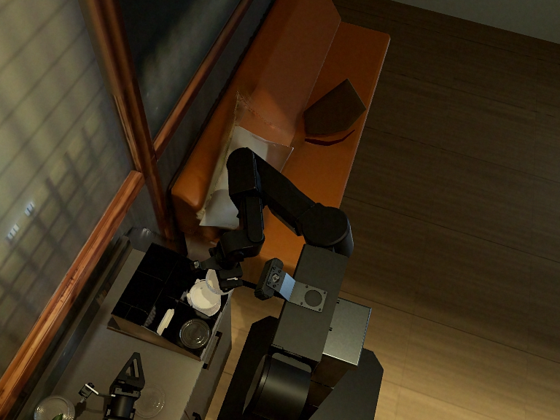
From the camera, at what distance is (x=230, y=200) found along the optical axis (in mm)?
1910

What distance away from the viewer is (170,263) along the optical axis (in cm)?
155.6

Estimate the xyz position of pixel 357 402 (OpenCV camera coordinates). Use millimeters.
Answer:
(323, 801, 1964)

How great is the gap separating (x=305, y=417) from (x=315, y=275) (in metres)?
0.974

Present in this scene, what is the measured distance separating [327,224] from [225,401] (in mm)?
1113

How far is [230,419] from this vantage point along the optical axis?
1.890m

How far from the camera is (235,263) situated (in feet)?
4.218

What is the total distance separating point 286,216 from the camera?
1255 mm

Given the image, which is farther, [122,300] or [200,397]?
[200,397]

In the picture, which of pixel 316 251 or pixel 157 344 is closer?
pixel 316 251

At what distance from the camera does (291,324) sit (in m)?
1.026

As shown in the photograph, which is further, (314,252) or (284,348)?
(314,252)

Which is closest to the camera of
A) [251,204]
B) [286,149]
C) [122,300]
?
[251,204]

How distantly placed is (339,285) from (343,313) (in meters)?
0.122

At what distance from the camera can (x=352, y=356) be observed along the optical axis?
43.98 inches

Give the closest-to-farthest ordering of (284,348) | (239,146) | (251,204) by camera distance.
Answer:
(284,348) → (251,204) → (239,146)

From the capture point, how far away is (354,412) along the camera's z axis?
6.377 ft

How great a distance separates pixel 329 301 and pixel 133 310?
25.15 inches

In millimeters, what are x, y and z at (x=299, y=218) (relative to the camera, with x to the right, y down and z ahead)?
(49, 21, 1202)

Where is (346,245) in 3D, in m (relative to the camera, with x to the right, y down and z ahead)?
(0.166, 0.088, 1.175)

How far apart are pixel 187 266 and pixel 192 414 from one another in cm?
55.0

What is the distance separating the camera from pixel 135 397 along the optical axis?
113.4 cm

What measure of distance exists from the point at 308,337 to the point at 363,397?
112.8 cm
